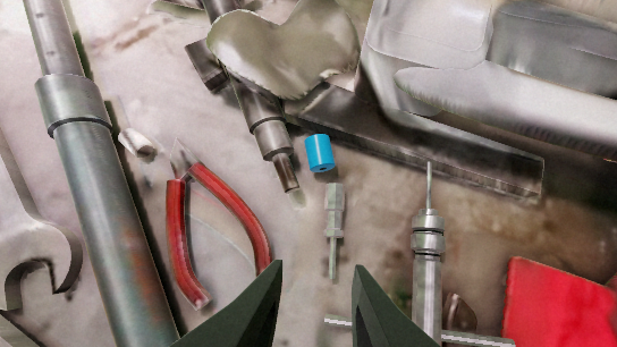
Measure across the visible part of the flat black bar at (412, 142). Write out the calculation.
Real size ≈ 3.1 cm
Endpoints: (407, 160), (421, 117)
Size in pixels = sqrt((421 - 407)^2 + (160 - 117)^2) = 45 px
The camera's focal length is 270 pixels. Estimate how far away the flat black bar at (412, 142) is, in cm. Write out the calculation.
Depth = focal length * real size / size in pixels = 270 * 3.1 / 45 = 18.6 cm
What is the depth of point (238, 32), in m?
0.161
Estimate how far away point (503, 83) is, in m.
0.137
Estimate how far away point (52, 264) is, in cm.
14.9
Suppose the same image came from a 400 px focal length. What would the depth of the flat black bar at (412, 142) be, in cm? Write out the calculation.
Depth = focal length * real size / size in pixels = 400 * 3.1 / 45 = 27.6 cm
